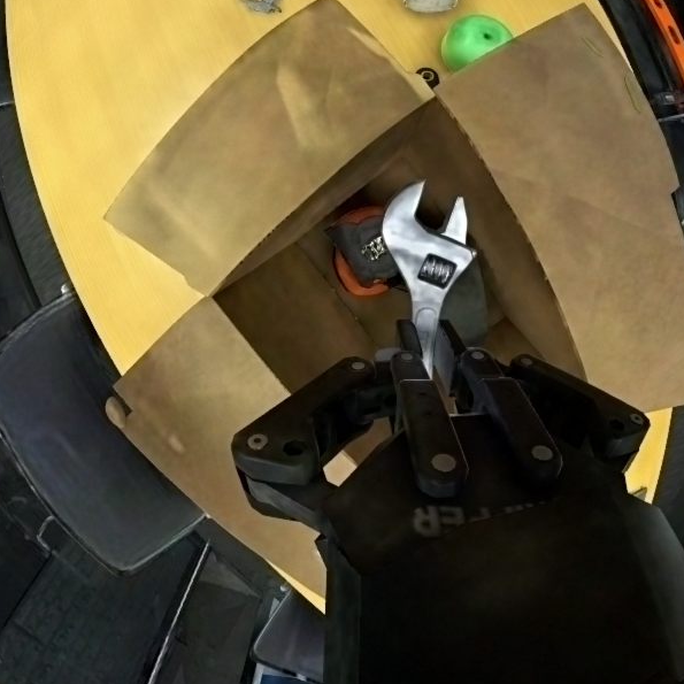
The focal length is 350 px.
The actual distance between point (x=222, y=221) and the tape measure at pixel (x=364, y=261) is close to 18.2 cm.
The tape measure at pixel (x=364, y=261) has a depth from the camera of 32.1 cm.
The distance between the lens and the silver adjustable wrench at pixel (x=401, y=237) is 13.7 cm.
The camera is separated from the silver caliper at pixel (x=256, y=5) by 27.7 cm.
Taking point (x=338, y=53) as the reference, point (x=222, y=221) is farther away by 3.8 cm.
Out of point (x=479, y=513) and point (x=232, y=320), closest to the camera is point (x=479, y=513).
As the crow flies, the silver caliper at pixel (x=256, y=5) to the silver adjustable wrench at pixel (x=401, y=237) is 42.2 cm.
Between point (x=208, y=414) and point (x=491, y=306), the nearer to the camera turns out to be point (x=208, y=414).
